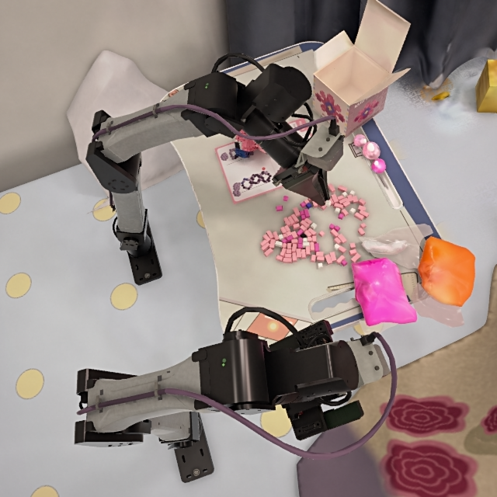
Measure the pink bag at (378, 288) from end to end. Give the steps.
Real size ≈ 11.8 cm
Edge pixels: (369, 260), (391, 326)
Apparent size = √((391 - 369)² + (326 - 260)²) = 70 px
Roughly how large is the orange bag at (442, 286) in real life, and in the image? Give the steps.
Real size ≈ 13.5 cm
Edge pixels: (434, 319), (454, 243)
Apparent size = √((454 - 434)² + (319 - 243)²) = 79 px
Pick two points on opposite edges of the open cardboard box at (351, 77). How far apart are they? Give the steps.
Real size ≈ 23.7 cm
Edge pixels: (315, 112), (409, 22)
Apparent size = √((409 - 315)² + (112 - 22)²) = 130 px
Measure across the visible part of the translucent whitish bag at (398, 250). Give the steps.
Real size ≈ 7.0 cm
Edge pixels: (394, 228), (401, 265)
Apparent size = √((401 - 394)² + (265 - 228)²) = 38 px
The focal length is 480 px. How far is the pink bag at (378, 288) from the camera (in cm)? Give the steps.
Depth = focal length · real size / apparent size = 480 · 11.8 / 70 = 80.9 cm
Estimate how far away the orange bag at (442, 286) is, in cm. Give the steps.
Depth = focal length · real size / apparent size = 480 · 13.5 / 79 = 82.0 cm
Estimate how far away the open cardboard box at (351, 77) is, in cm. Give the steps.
Depth = focal length · real size / apparent size = 480 · 23.7 / 130 = 87.5 cm
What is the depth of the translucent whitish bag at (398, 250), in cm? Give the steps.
Depth = focal length · real size / apparent size = 480 · 7.0 / 38 = 88.4 cm
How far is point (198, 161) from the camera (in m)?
0.986
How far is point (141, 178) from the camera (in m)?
1.303
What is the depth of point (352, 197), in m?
0.894
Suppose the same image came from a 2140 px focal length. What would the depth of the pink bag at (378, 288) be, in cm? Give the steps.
Depth = focal length · real size / apparent size = 2140 · 11.8 / 70 = 360.7 cm
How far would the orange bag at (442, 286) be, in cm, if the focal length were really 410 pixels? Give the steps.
Depth = focal length · real size / apparent size = 410 · 13.5 / 79 = 70.1 cm
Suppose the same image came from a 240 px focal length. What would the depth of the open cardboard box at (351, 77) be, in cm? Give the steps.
Depth = focal length · real size / apparent size = 240 · 23.7 / 130 = 43.8 cm
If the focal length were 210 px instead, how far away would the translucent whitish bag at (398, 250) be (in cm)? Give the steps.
Depth = focal length · real size / apparent size = 210 · 7.0 / 38 = 38.7 cm
